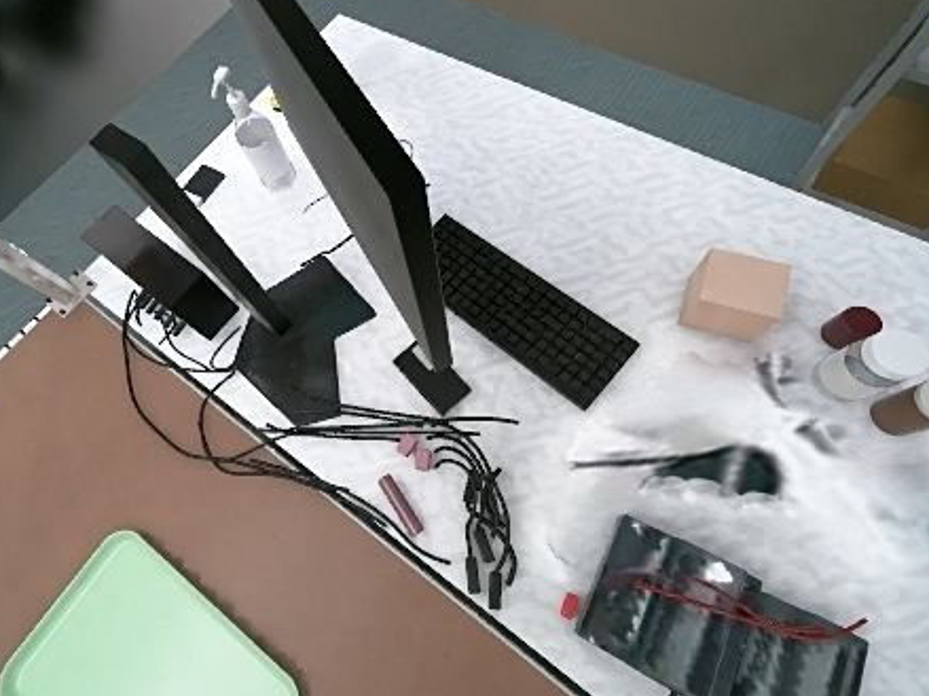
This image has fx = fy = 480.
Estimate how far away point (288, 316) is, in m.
0.82
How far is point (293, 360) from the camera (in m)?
0.79
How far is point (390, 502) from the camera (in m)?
0.68
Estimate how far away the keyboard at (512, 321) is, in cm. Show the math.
Actual size ≈ 13.4 cm
Edge pixels: (496, 346), (541, 278)
Apparent size = √((541 − 496)² + (346 − 278)²) = 82 px
Distance = focal length × actual size ÷ apparent size = 480 × 13.4 ÷ 82 = 78.4 cm
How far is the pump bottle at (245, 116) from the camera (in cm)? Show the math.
Actual size ≈ 22.8 cm
Edge pixels: (217, 69), (287, 187)
Apparent size = √((287 − 217)² + (187 − 69)²) = 137 px
Distance = focal length × actual size ÷ apparent size = 480 × 22.8 ÷ 137 = 79.9 cm
